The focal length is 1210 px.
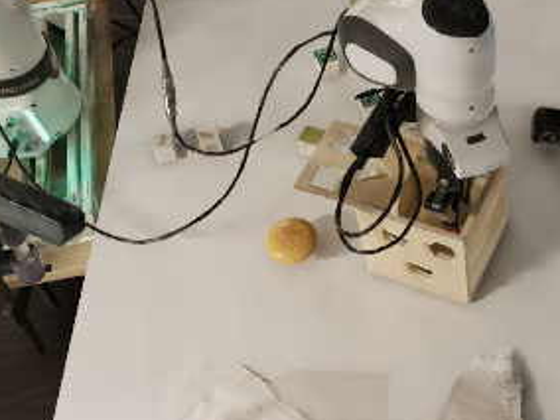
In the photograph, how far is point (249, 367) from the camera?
1.56 m

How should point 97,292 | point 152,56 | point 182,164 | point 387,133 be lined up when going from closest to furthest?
point 387,133 < point 97,292 < point 182,164 < point 152,56

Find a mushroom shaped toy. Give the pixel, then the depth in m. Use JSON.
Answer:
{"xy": [298, 231], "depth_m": 1.605}

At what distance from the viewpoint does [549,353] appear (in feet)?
4.92

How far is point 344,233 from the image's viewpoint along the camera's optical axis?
131.5 cm

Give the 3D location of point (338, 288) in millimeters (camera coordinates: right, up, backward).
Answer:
(77, -104, -1604)

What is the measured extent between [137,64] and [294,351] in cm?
59.5

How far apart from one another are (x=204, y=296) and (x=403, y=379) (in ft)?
0.97

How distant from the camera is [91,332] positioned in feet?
5.34

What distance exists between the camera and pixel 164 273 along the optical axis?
1.67m

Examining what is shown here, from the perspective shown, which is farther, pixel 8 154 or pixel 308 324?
pixel 8 154

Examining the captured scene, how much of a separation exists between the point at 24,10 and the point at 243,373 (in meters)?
0.63

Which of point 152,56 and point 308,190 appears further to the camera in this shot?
point 152,56

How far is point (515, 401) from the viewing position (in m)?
1.46

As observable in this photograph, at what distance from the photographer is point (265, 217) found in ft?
5.55

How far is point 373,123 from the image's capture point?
4.554 feet

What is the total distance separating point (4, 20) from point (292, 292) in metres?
0.56

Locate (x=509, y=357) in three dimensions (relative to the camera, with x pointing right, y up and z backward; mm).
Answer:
(283, -182, -1500)
